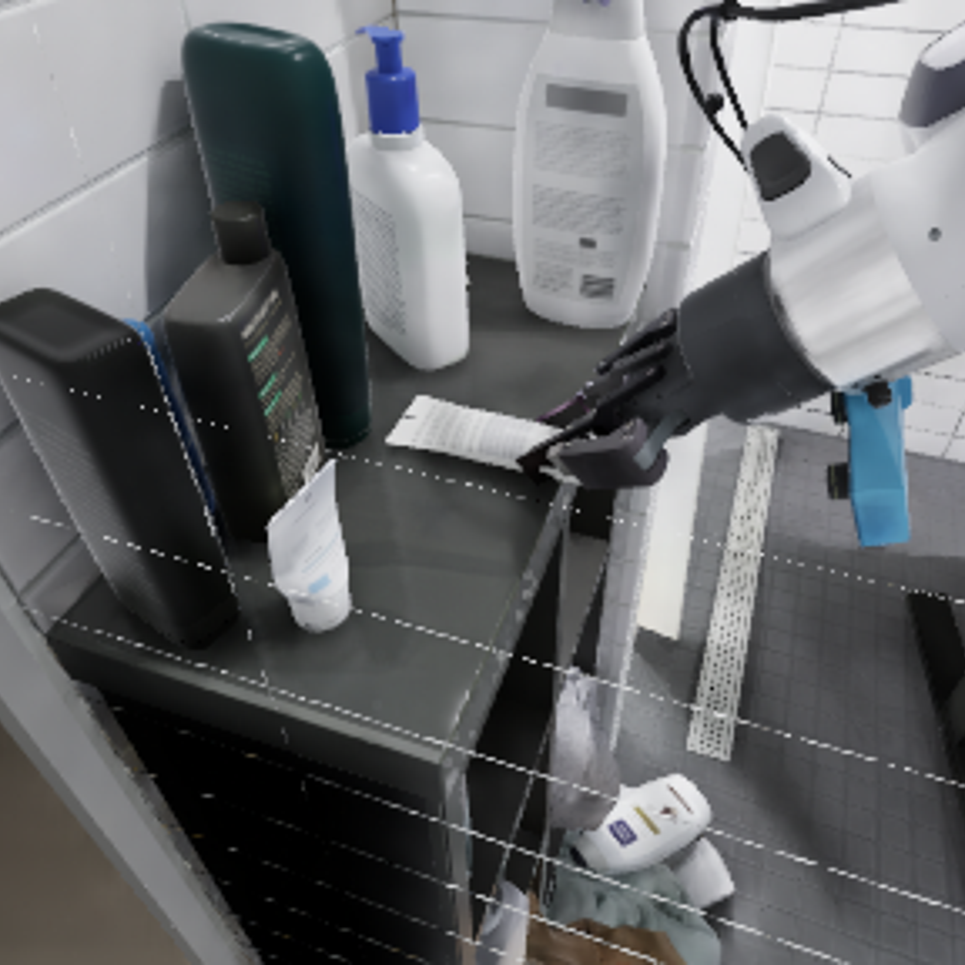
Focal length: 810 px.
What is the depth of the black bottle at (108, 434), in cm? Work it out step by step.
Real span ~ 17.4 cm
Endpoints: (35, 288), (212, 642)
Apparent span = sqrt((212 - 35)**2 + (642 - 288)**2) = 396 px
Depth = focal length * real span / apparent span = 810 * 17.4 / 396 = 35.6 cm
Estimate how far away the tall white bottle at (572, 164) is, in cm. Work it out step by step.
Real span ~ 10.2 cm
Endpoints: (513, 164), (662, 164)
Apparent span = 662 - 513 = 149 px
Depth = focal length * real span / apparent span = 810 * 10.2 / 149 = 55.4 cm
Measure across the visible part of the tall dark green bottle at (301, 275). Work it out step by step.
Real span ~ 22.7 cm
Endpoints: (246, 23), (340, 448)
Apparent span = sqrt((340 - 246)**2 + (448 - 23)**2) = 435 px
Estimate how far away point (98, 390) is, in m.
0.30
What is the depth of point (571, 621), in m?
0.76
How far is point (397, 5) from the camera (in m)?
0.59
